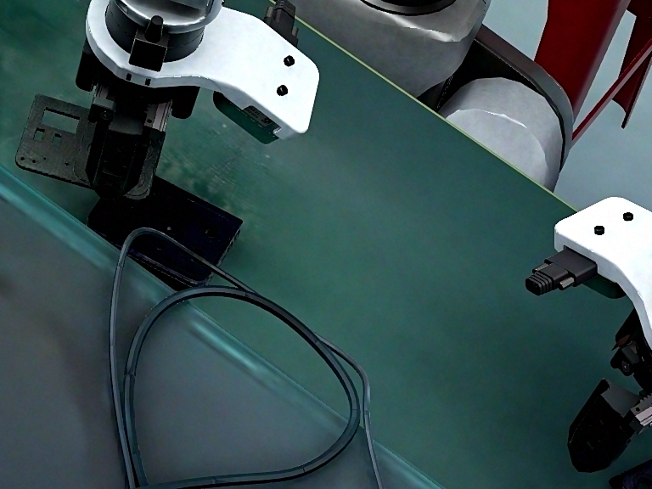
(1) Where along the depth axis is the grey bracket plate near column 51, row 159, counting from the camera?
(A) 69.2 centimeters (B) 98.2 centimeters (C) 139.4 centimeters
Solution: B
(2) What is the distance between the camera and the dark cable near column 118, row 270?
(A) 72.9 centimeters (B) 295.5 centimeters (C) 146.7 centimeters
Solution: A
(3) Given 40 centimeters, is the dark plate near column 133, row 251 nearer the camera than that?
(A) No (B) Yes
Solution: A
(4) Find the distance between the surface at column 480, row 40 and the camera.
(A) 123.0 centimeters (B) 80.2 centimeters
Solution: A
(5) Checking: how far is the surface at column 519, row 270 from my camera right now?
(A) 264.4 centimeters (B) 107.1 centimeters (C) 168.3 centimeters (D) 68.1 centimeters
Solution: B
